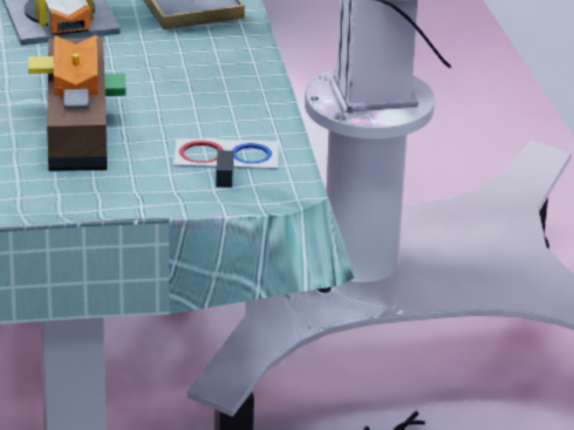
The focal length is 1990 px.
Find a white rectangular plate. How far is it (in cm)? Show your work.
Pixel: (227, 162)
Edges: (173, 162), (277, 165)
Span in the image = √((277 - 173)² + (165 - 162)²) = 104 px
True span ≈ 12.7 cm
Depth = focal length · true span / span in the image = 1990 · 12.7 / 104 = 243.0 cm
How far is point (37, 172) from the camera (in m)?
2.433
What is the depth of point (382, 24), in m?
2.906
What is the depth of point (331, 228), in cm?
237.5
